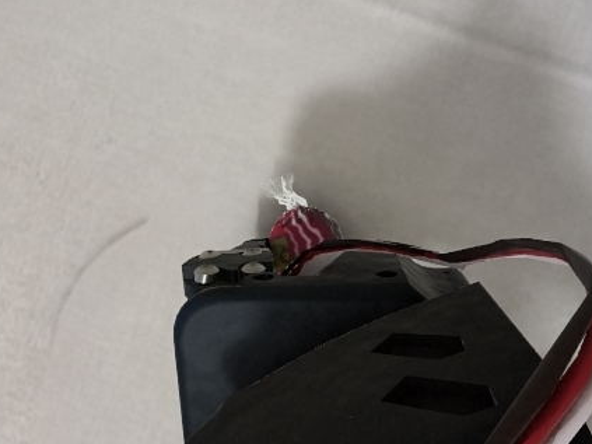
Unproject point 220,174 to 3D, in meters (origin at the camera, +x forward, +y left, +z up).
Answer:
(0.215, 0.029, 0.019)

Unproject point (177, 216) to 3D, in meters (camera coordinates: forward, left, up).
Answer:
(0.217, 0.047, 0.002)

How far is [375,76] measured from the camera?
0.21 meters

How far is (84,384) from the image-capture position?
0.22m

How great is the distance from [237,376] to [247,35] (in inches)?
5.88

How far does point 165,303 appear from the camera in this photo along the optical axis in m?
0.22

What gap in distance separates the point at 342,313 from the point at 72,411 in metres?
0.16

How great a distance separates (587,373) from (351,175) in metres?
0.16

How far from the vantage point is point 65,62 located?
0.739 feet

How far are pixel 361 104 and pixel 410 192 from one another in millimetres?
39

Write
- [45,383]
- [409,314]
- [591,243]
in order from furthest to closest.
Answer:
[45,383] > [591,243] > [409,314]

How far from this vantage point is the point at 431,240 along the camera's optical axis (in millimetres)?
204

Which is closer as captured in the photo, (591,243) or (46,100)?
(591,243)

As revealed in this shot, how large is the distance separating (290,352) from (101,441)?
148 millimetres

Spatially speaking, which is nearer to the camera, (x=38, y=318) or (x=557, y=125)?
(x=557, y=125)

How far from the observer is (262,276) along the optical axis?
11.3 centimetres

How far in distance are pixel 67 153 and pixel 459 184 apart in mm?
155

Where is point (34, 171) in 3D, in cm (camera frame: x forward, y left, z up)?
(22.5, 10.6, 2.0)

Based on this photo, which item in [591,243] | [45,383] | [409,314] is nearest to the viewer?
[409,314]

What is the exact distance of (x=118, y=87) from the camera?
0.22 metres

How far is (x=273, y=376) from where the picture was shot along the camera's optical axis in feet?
0.31

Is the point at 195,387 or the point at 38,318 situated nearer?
the point at 195,387

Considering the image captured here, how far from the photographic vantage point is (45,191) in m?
0.23
